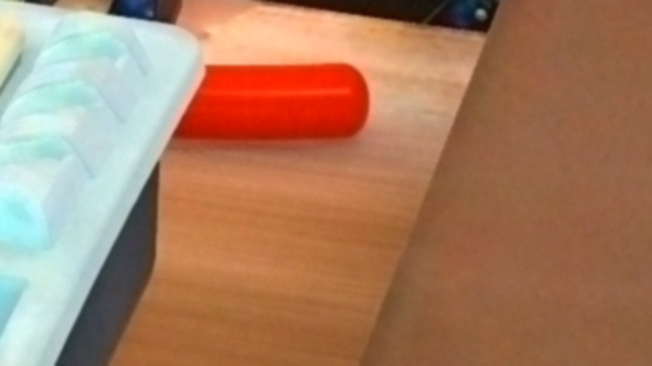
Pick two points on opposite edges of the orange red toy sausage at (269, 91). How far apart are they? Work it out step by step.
Physical size ≈ 2.6 cm
Opposite edges: (269, 65), (269, 141)
Size in pixels = 141 - 65 = 76 px
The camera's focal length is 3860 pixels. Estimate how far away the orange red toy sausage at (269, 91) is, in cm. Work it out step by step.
Distance from the camera = focal length * physical size / size in pixels = 3860 * 2.6 / 76 = 132.1 cm
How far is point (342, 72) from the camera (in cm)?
134.6
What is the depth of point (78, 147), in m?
1.17
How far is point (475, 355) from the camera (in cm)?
107.0
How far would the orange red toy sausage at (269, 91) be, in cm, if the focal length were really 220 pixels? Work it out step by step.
Distance from the camera = focal length * physical size / size in pixels = 220 * 2.6 / 76 = 7.5 cm
